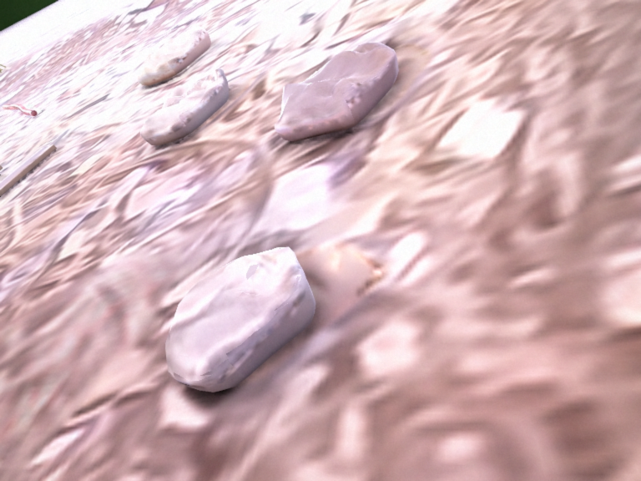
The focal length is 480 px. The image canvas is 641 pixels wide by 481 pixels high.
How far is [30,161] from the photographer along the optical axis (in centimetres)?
49.7

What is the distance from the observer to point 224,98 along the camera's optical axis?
15.53 inches

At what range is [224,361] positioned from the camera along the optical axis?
0.157m

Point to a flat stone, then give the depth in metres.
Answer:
[370, 79], 0.273 metres

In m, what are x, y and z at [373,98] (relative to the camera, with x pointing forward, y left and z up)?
(0.275, -0.031, 0.081)

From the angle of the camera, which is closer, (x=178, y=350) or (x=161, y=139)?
(x=178, y=350)

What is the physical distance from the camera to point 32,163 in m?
0.492

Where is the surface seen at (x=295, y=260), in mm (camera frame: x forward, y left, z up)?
(177, 9, -7)

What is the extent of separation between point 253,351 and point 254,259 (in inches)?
1.45

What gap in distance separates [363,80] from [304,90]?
3.7 cm

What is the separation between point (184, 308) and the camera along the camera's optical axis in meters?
0.174

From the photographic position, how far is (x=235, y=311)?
0.539 feet

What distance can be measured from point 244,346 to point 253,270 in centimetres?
3.0

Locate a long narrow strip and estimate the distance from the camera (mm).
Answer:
(9, 179), 473 mm

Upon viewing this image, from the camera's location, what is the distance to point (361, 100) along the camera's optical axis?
267 millimetres

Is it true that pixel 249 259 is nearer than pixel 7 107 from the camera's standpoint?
Yes

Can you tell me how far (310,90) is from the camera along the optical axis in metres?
0.282

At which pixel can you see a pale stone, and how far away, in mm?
(208, 358), 156 mm

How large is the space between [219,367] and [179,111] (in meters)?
0.266

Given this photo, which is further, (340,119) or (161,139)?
(161,139)
